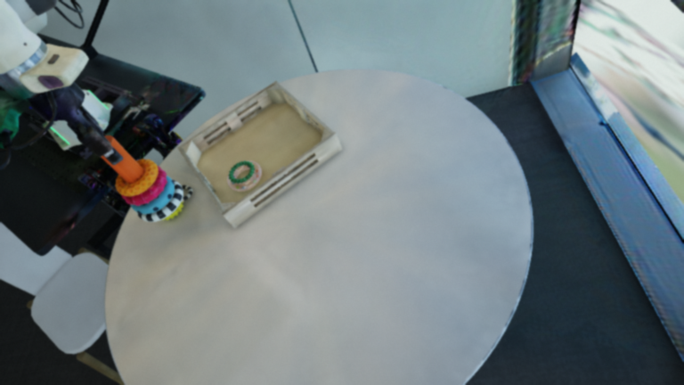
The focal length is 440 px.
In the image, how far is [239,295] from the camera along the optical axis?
861mm

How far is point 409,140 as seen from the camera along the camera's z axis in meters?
0.98

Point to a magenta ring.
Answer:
(148, 193)

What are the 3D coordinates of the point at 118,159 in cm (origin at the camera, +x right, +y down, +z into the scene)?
(-41.2, -6.0, 81.1)

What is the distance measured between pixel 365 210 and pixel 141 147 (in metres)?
0.73

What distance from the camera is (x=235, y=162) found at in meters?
1.07

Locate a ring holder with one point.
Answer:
[129, 168]

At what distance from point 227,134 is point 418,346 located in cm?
71.8

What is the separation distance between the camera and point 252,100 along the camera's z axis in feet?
3.69

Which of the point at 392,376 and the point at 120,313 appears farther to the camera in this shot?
the point at 120,313

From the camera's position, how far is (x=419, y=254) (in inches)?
31.97

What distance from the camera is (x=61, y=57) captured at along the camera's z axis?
2.146 ft

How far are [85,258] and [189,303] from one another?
50.28 inches

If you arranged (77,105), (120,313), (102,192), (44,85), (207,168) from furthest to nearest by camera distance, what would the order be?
(102,192) > (207,168) > (120,313) > (77,105) > (44,85)

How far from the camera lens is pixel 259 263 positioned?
2.928 ft

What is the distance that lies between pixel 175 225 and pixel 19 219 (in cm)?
53.3

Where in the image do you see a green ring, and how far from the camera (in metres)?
(244, 179), 0.992 metres

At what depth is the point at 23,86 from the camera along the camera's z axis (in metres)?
0.65

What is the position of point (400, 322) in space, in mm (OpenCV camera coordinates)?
(99, 220, 749)

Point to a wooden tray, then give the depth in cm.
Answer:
(285, 130), 109.5 cm

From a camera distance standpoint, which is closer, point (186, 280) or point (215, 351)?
point (215, 351)
